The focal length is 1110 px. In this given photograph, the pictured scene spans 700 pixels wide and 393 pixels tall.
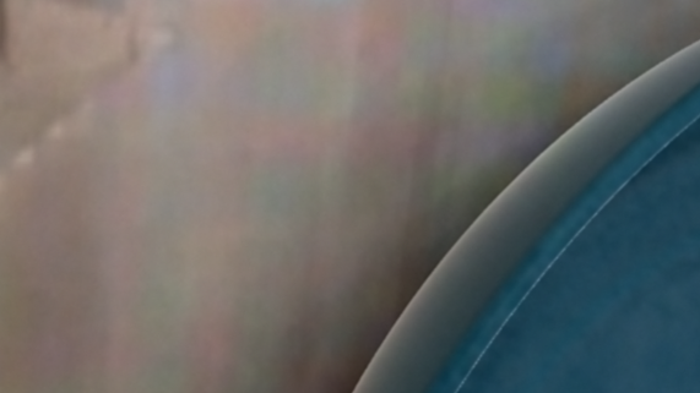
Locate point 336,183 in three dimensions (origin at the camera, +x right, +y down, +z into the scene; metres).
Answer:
(-0.002, -0.002, 0.137)

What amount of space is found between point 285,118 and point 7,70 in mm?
33

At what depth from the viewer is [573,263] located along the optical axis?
156 millimetres

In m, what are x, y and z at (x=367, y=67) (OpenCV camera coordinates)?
(0.002, -0.016, 0.134)

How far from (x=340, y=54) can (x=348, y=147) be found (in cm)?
1.2

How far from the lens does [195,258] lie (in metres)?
0.13

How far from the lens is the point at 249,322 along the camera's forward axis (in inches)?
5.37

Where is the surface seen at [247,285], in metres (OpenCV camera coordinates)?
(-0.013, 0.011, 0.135)

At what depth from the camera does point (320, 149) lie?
134 millimetres

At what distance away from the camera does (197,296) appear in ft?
0.43

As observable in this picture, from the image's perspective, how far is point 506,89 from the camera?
0.15 metres

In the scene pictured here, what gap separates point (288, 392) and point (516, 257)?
1.73 inches

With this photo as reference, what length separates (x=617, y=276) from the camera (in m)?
0.16

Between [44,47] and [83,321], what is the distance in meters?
0.03

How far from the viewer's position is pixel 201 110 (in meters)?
0.12

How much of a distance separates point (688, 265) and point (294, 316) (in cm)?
6.4

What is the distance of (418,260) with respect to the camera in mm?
148
